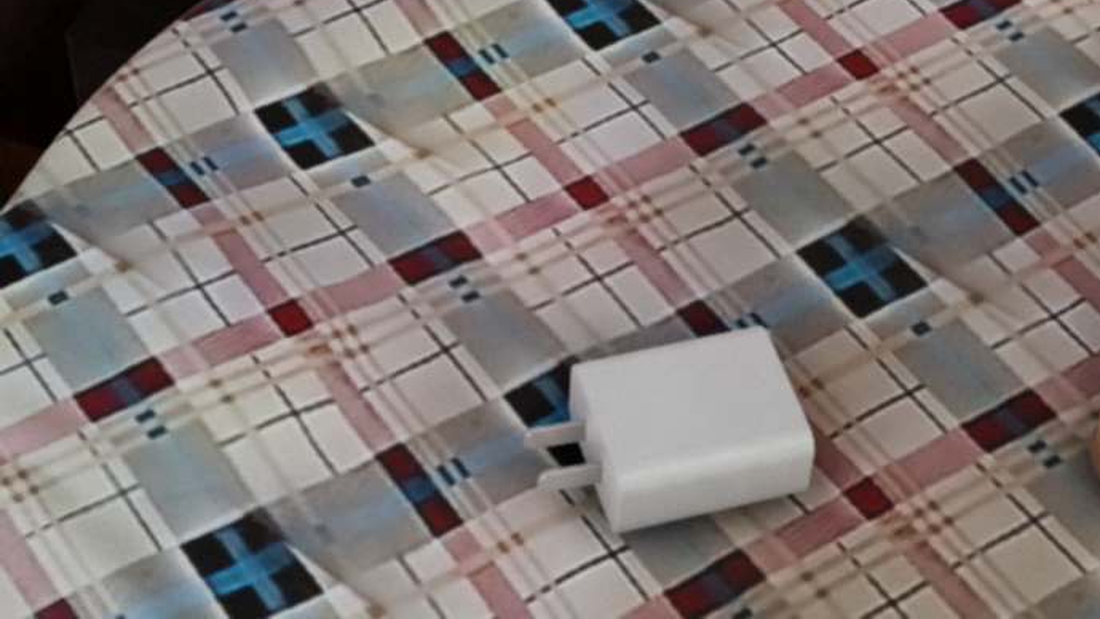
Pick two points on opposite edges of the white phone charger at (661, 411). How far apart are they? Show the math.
True size ≈ 3.9 cm
Opposite edges: (647, 349), (686, 518)
Size in pixels = sqrt((686 - 647)^2 + (518 - 349)^2) = 173 px
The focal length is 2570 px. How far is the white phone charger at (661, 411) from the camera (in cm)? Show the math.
Depth = focal length * true size / size in pixels = 2570 * 3.9 / 173 = 57.9 cm
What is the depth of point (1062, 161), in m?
0.658
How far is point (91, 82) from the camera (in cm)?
116.9
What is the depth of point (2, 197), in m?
1.210
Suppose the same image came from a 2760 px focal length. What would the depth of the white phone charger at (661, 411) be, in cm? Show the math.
Depth = focal length * true size / size in pixels = 2760 * 3.9 / 173 = 62.2 cm
